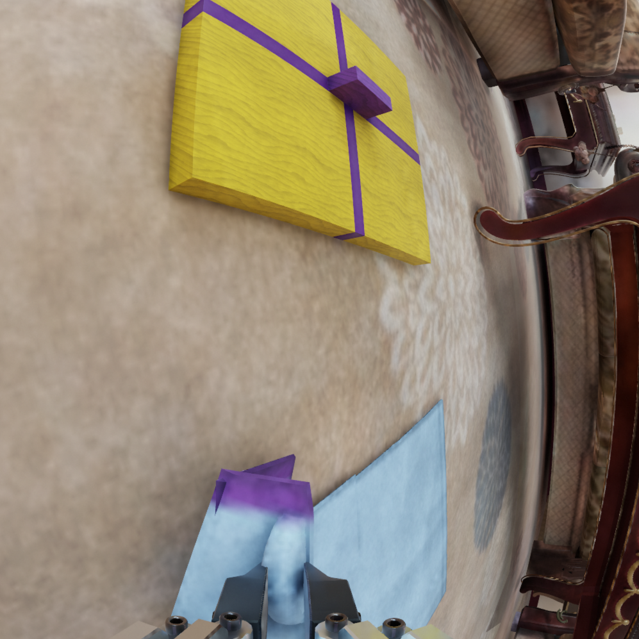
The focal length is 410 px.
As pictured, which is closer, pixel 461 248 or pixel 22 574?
pixel 22 574

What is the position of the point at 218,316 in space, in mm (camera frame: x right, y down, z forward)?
(-52, -2, 208)

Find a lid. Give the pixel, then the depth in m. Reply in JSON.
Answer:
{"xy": [322, 86], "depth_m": 0.273}

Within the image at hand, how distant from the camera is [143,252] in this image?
0.173 metres

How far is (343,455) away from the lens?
0.296 meters

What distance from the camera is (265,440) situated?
0.752 feet

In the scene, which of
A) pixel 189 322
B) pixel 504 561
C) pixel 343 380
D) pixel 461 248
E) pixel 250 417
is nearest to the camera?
pixel 189 322

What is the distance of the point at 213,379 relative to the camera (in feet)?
0.663

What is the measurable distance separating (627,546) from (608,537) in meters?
0.931

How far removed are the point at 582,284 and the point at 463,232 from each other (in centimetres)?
134.9

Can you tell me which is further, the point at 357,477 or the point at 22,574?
the point at 357,477

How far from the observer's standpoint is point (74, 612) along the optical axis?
0.397 ft

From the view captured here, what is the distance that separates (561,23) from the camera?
2.204 ft

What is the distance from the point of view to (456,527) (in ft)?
1.794

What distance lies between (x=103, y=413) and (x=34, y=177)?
10.3cm

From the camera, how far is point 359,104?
299mm

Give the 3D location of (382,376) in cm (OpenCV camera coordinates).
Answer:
(5.6, 5.0, 35.4)

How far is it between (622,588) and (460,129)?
1037 mm
